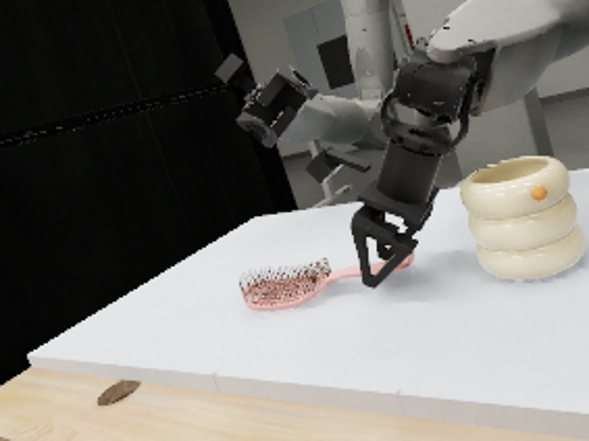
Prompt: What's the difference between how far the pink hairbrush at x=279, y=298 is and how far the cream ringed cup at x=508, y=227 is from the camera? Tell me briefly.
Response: It's 15.4 cm farther away.

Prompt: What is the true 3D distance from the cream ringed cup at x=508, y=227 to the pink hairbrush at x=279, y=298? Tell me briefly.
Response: roughly 27.3 cm

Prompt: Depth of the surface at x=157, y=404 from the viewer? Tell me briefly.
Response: About 55.3 cm from the camera.

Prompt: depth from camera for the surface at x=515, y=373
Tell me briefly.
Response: 36.1 cm, roughly.

